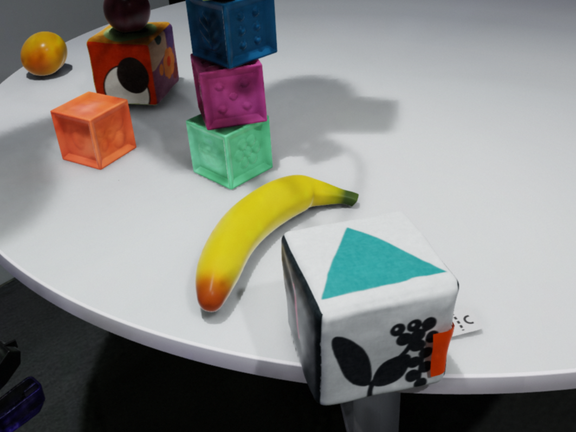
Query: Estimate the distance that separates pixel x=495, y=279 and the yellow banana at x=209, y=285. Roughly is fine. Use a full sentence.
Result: Measured in 3D, the distance from pixel x=495, y=279 to the yellow banana at x=209, y=285 is 20 cm.
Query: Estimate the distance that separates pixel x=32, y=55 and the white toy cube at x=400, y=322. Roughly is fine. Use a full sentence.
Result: Measured in 3D, the distance from pixel x=32, y=55 to the white toy cube at x=400, y=322 is 68 cm.
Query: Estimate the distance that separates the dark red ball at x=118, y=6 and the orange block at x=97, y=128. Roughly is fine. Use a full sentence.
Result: Measured in 3D, the distance from the dark red ball at x=118, y=6 to the orange block at x=97, y=128 is 17 cm.
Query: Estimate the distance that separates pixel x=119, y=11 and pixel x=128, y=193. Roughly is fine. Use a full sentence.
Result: Measured in 3D, the distance from pixel x=119, y=11 to pixel x=128, y=193 is 23 cm.
